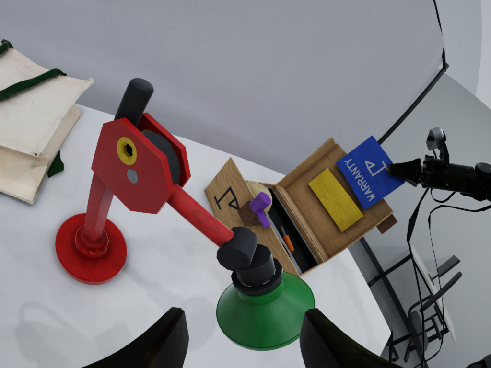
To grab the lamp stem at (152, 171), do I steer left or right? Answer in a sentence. With respect to the fingers, the lamp stem at (152, 171) is located on the left.
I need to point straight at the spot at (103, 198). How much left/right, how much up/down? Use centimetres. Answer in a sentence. To line the gripper up with the spot at (103, 198), it should move 10.6 cm to the left and 4.7 cm up.
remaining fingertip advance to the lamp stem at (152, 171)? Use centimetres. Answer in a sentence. The gripper's remaining advance to be level with the lamp stem at (152, 171) is 2.9 cm.
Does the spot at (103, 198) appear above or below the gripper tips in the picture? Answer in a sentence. The spot at (103, 198) appears above the gripper tips in the picture.
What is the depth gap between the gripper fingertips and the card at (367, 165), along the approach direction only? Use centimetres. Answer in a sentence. Ignoring sideways offset, the card at (367, 165) is ahead of the fingertips along the approach axis by 35.1 cm.
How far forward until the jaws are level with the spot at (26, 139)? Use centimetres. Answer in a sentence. Depth-wise, along the approach, the spot at (26, 139) lies in front of the fingers by 6.7 cm.
